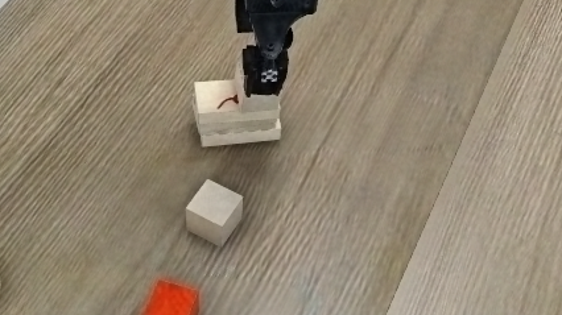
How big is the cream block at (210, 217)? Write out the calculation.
Physical size ≈ 4.0 cm
Endpoints: (201, 237), (226, 188)
Apparent size = sqrt((226 - 201)^2 + (237 - 188)^2) = 55 px
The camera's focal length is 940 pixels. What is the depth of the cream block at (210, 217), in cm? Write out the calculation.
Distance from the camera = focal length * physical size / apparent size = 940 * 4.0 / 55 = 68.4 cm
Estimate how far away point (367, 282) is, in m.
0.679
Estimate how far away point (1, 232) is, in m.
0.659
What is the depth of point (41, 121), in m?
0.718
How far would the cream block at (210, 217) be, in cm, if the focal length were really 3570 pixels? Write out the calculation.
Distance from the camera = focal length * physical size / apparent size = 3570 * 4.0 / 55 = 259.6 cm
